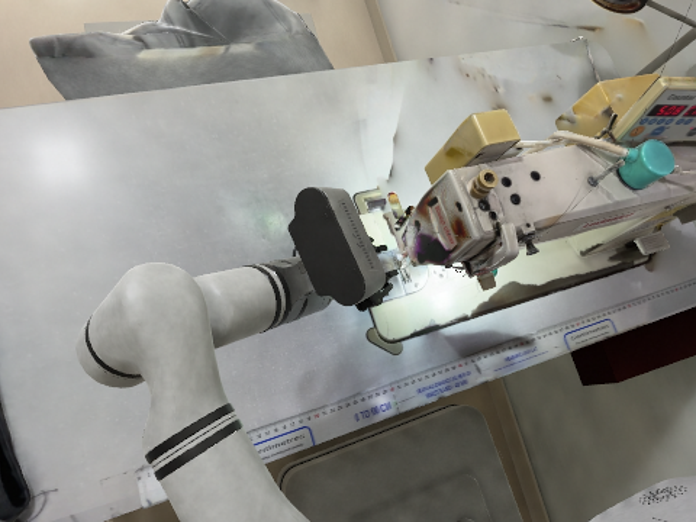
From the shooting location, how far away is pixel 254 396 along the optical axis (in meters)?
0.578

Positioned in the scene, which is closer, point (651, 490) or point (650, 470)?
point (651, 490)

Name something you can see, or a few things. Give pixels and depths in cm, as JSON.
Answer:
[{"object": "thread stand", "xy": [683, 41], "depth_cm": 73.7}, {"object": "teal cylinder", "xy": [643, 157], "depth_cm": 49.3}]

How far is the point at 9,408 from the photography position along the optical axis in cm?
51.6

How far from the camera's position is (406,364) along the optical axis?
63.3 cm

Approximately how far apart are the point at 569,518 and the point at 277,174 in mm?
1194

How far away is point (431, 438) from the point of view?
1.120 meters

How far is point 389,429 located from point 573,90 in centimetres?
83.6

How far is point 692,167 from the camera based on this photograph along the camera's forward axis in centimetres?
55.4

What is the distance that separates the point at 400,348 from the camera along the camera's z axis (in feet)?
2.092

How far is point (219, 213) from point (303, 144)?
0.155 metres

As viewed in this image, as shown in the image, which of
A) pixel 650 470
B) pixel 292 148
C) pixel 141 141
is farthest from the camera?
pixel 650 470

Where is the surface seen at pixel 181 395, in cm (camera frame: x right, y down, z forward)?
(-9.8, 7.9, 29.5)

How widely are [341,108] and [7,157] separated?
425mm

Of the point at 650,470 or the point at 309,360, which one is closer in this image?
the point at 309,360

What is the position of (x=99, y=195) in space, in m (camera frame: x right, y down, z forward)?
(-0.300, -0.080, 0.602)

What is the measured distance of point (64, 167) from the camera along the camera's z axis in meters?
0.602

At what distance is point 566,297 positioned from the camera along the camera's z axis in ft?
2.366
